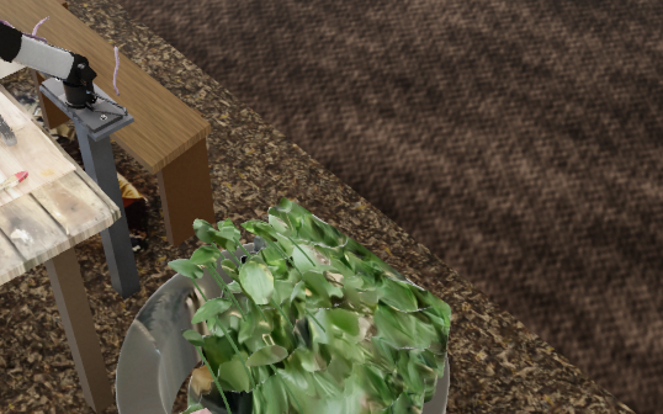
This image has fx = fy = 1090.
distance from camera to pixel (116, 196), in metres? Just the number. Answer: 2.58
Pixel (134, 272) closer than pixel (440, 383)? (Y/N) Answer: N.
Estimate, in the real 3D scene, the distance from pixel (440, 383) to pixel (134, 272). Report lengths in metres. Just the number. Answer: 0.89
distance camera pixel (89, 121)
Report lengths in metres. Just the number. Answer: 2.32
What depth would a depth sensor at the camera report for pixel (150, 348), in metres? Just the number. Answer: 2.41
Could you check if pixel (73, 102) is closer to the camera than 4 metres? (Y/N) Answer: Y.
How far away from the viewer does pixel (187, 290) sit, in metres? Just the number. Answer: 2.52
